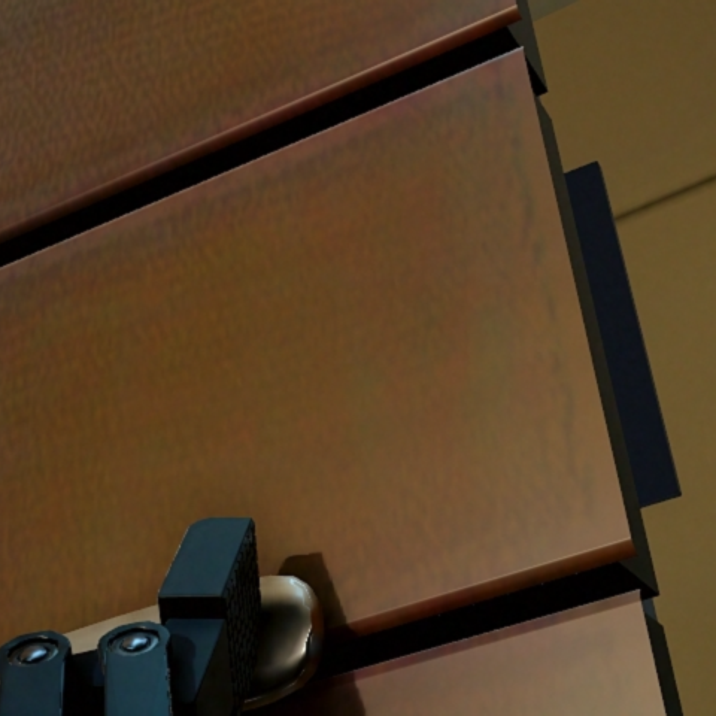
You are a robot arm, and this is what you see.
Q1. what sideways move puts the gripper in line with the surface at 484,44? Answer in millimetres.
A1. Just about 7mm to the left.

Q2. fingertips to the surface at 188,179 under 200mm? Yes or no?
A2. Yes.

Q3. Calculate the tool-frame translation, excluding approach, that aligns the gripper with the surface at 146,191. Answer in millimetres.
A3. Translate 65mm to the left and 33mm up.

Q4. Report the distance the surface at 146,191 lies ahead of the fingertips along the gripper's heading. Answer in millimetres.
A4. Approx. 74mm.

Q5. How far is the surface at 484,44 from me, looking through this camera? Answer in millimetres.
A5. Somewhere near 195mm.

